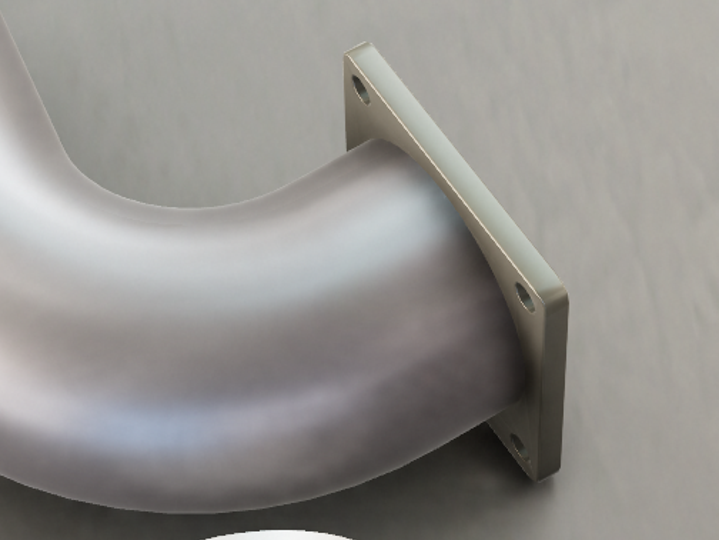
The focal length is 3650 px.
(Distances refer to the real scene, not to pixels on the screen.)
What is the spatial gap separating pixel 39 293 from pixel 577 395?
19.4cm

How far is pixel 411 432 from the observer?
1105mm

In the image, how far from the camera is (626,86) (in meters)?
1.259

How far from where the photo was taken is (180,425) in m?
1.086

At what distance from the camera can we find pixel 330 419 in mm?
1090

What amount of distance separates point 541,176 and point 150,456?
209mm

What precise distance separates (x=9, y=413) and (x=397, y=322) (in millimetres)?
120

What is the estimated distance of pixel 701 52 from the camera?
126.8 centimetres

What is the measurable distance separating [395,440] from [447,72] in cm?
19.8

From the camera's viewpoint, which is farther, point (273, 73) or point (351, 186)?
point (273, 73)

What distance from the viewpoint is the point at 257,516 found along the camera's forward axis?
1.157 meters

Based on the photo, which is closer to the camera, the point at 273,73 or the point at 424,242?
the point at 424,242

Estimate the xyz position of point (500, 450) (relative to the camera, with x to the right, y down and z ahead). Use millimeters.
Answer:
(45, 58, 1173)

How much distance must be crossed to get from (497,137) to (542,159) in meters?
0.018

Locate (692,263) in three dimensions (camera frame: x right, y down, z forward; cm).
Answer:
(11.1, -0.2, 121.6)

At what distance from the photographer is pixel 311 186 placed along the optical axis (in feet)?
3.657

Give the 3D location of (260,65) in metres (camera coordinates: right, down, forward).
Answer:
(-0.034, -0.071, 1.262)

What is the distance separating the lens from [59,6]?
1275 mm

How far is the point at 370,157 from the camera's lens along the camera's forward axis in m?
1.118

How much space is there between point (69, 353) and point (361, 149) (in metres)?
0.114
